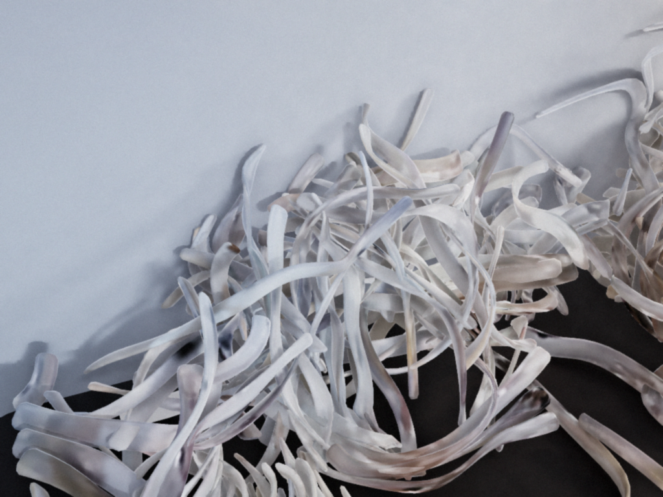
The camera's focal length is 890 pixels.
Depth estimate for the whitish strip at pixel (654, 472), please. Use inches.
15.6 inches
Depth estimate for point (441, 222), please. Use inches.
16.3 inches
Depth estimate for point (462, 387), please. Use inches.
15.8 inches
